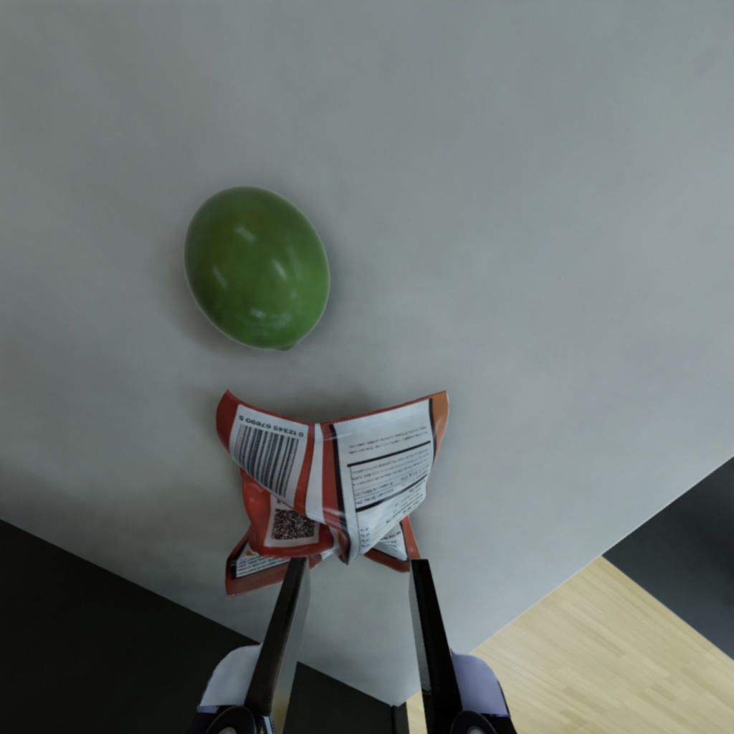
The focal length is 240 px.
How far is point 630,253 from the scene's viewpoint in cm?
13.3

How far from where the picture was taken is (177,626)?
0.184 metres

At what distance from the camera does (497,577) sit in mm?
193

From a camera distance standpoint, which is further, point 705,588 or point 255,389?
point 705,588

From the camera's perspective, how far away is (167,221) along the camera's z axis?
0.410ft

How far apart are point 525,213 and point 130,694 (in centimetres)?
37.0

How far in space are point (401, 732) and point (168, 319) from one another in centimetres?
40.0

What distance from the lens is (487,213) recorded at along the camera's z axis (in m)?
0.127

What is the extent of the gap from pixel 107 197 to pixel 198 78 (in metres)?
0.073

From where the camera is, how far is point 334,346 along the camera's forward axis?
0.143 m

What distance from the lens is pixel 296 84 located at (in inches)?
4.40

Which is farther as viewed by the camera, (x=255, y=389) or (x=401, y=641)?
(x=401, y=641)

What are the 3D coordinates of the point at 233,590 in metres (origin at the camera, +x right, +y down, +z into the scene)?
(-0.079, 0.132, 0.142)

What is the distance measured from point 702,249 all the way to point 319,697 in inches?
16.59

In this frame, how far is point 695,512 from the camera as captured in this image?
0.726ft

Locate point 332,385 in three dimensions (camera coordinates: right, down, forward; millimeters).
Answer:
(-22, 11, 149)

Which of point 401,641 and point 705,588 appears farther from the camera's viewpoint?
point 705,588
